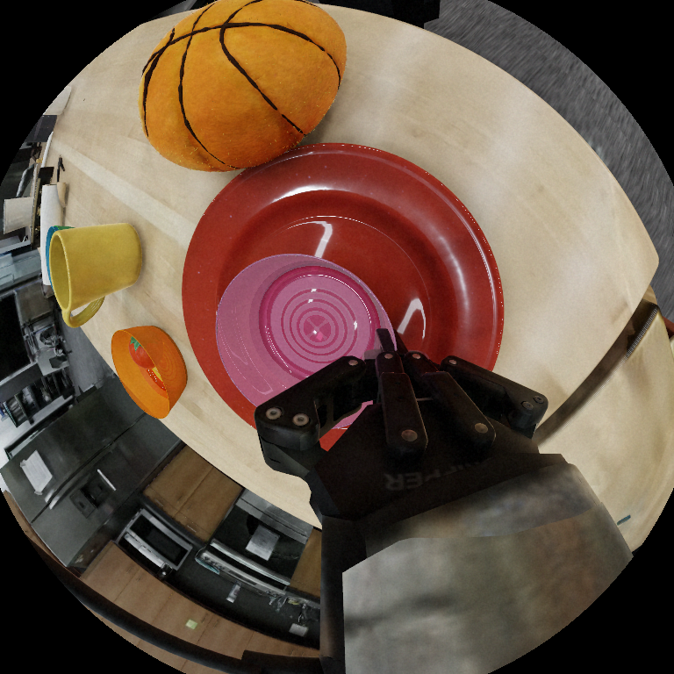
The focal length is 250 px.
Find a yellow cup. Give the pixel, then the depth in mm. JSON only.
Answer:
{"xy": [85, 257], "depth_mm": 148}

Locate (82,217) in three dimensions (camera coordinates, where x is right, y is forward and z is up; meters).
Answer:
(-0.417, 0.233, 0.197)

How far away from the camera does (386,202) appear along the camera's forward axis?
0.464 feet

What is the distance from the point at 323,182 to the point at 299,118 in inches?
1.92

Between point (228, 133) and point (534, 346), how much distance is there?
0.253m

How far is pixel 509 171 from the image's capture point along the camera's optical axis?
0.406ft

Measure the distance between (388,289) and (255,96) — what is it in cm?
14.6

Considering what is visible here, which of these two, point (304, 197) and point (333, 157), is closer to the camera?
point (333, 157)

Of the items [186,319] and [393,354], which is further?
[186,319]

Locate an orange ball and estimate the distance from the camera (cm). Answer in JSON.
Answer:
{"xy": [226, 99], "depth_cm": 7.2}

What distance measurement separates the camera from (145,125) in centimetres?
8.0

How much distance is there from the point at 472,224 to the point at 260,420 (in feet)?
0.489

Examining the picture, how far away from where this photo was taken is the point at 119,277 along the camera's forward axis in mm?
201

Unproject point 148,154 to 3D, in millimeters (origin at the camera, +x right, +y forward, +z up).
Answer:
(-210, 175, 203)

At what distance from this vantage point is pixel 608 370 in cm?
15.3

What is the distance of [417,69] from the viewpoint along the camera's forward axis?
4.19 inches

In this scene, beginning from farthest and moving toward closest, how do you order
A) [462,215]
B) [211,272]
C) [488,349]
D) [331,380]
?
[211,272] > [488,349] > [462,215] > [331,380]

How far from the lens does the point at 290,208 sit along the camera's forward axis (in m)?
0.163

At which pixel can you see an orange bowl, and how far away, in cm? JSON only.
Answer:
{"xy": [159, 383], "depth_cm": 29.1}

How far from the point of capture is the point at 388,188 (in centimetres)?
13.5
